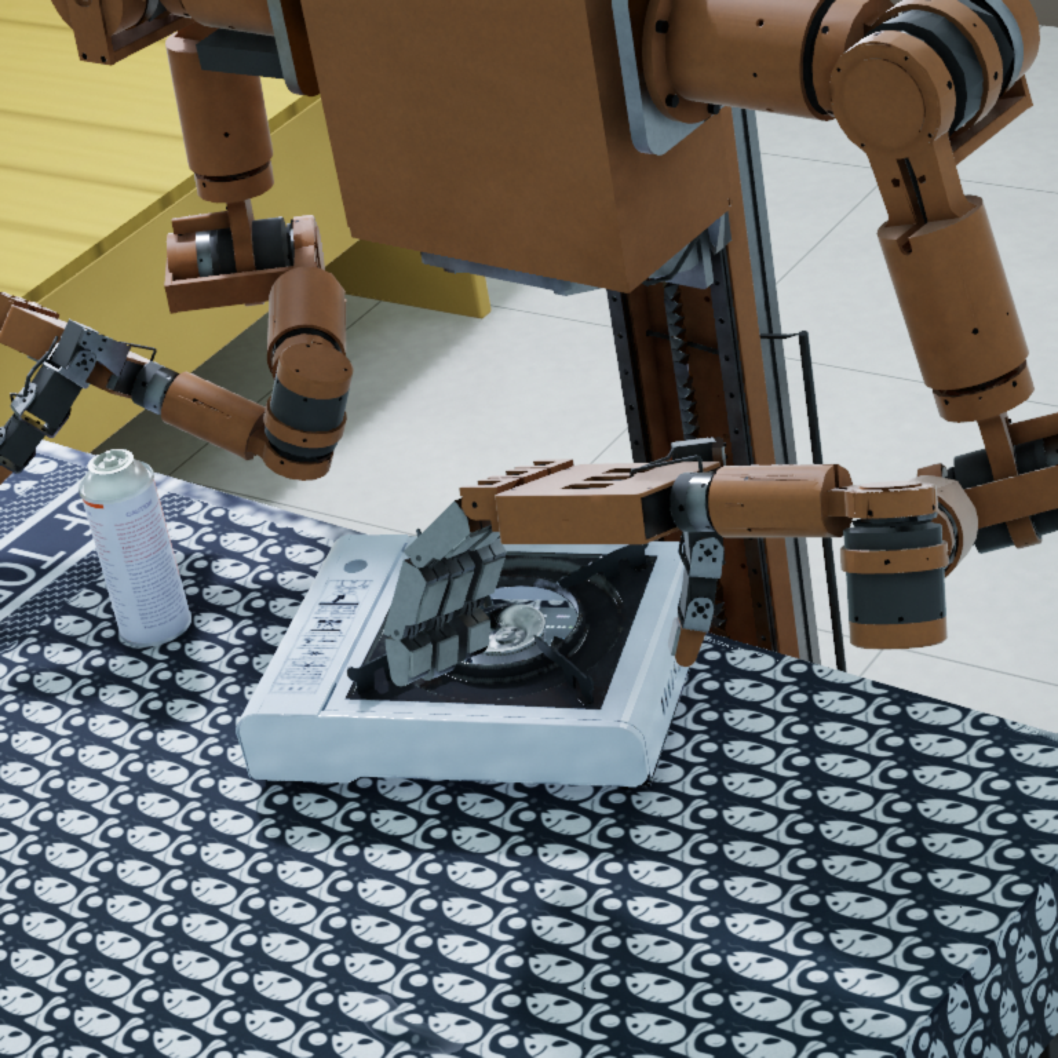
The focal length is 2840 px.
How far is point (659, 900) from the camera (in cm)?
212.4
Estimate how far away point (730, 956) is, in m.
2.060
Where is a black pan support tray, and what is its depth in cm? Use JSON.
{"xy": [605, 631], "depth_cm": 230.2}
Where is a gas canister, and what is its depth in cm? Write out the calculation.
Position in the image: (124, 515)
Edges: (99, 556), (169, 538)
Size in pixels = sqrt((169 - 99)^2 + (556 - 538)^2) = 72 px
Actual size ≈ 6.3 cm
Depth = focal length * actual size / size in pixels = 2840 * 6.3 / 72 = 248.5 cm
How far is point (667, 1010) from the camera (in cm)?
202.3
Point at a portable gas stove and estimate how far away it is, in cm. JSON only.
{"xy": [313, 677], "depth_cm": 229.4}
